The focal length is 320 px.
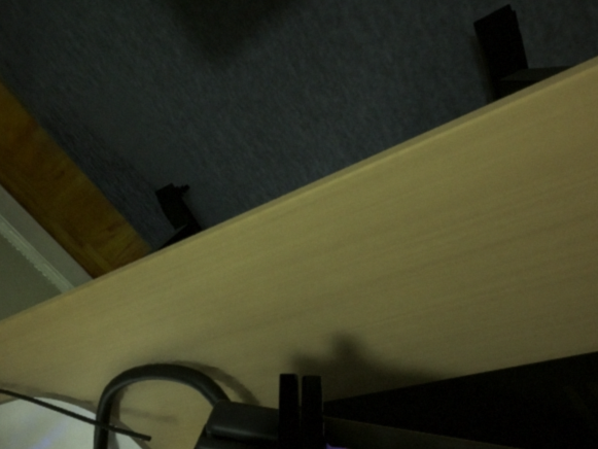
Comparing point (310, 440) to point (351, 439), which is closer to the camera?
point (310, 440)

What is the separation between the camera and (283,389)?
0.117m

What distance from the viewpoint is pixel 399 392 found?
23.3cm

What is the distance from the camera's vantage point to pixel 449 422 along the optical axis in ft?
0.652

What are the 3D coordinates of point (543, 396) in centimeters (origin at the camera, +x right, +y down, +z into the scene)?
(14.7, 10.4, 18.7)

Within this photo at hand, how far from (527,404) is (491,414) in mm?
21

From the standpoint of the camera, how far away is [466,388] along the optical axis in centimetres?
21.3

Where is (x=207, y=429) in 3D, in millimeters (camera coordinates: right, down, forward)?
(-38, 85, 129)

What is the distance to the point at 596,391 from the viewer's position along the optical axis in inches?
6.97

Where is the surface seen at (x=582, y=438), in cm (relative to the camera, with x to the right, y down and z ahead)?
(14.8, 11.2, 16.3)

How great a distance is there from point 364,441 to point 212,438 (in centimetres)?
6.1

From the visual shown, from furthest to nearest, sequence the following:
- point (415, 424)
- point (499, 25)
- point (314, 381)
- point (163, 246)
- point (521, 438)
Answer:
point (163, 246) → point (499, 25) → point (415, 424) → point (521, 438) → point (314, 381)

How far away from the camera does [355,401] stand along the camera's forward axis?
244mm

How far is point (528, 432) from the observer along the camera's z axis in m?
0.175

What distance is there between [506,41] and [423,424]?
2.882 feet

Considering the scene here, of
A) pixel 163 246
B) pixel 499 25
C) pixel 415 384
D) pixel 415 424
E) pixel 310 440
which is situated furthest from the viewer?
pixel 163 246

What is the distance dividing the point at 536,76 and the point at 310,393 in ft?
2.582

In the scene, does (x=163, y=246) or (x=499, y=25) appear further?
(x=163, y=246)

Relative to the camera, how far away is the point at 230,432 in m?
0.127

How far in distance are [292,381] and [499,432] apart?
0.485ft

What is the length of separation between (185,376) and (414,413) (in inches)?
6.72

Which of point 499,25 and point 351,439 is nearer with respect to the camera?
point 351,439

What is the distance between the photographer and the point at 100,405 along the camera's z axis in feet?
0.966
